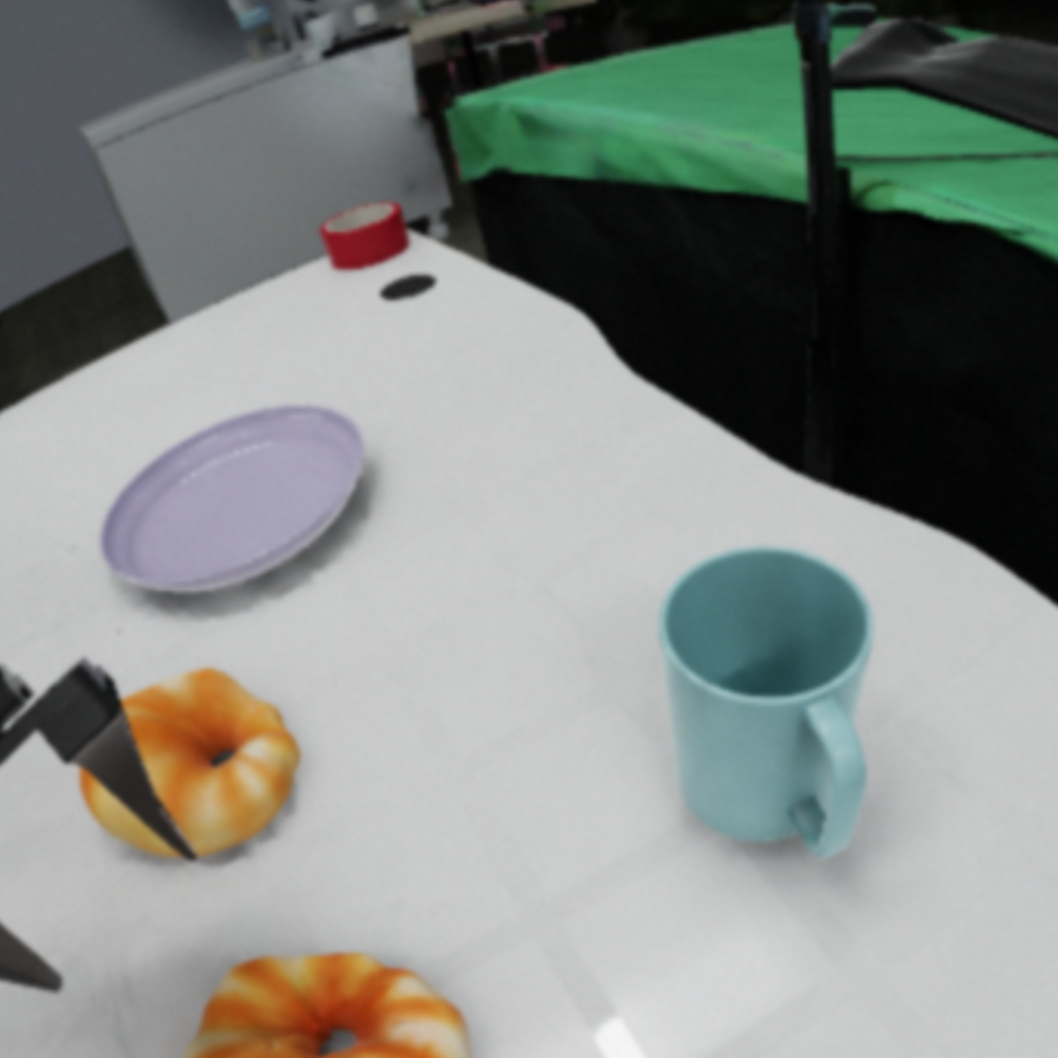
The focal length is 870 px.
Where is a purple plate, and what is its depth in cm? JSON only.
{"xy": [177, 524], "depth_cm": 60.5}
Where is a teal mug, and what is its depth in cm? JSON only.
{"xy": [808, 632], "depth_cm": 32.6}
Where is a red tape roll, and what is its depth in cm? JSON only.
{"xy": [344, 236], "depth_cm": 88.3}
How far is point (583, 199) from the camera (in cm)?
95.2
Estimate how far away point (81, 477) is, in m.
0.712
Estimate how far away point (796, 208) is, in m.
0.644
